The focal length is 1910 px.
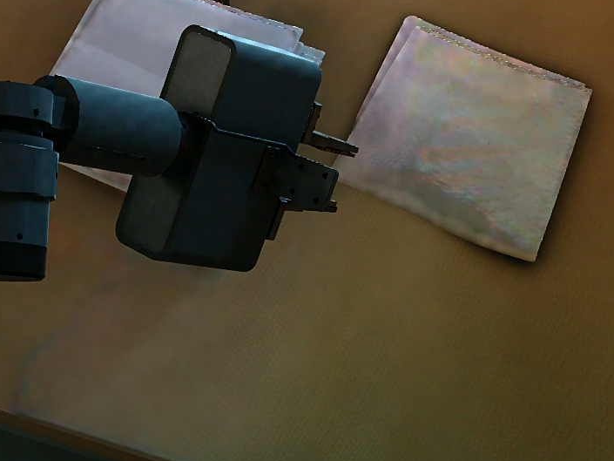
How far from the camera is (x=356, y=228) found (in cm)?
134.3

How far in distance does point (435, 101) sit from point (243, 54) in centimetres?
29.8

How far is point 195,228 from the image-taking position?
1.128 meters

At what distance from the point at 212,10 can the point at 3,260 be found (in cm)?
39.0

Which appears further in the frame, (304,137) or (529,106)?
(529,106)

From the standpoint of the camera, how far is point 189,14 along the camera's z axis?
1.318 metres

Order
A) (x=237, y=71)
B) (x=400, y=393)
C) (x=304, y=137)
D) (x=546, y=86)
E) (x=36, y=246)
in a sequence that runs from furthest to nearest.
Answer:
(x=546, y=86) → (x=400, y=393) → (x=304, y=137) → (x=237, y=71) → (x=36, y=246)

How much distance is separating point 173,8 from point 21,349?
0.841 feet

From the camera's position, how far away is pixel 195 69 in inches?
44.07

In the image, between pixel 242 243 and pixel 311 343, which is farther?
pixel 311 343

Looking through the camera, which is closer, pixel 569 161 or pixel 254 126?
pixel 254 126

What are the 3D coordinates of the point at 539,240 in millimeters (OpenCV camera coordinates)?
(160, 7, 1318)

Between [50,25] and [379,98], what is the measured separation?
252 millimetres

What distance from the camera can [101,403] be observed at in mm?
1285

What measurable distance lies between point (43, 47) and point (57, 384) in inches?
10.52

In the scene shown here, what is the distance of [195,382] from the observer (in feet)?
4.239

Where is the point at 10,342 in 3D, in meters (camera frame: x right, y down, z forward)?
(-0.203, 0.076, 1.305)

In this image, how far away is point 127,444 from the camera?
1.273 meters

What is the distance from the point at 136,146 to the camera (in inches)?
42.00

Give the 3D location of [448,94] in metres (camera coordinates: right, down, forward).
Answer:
(0.102, -0.098, 1.377)

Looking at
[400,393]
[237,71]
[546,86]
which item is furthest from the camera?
[546,86]

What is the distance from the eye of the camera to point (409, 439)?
1.274 m

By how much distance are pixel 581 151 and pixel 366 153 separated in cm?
15.4
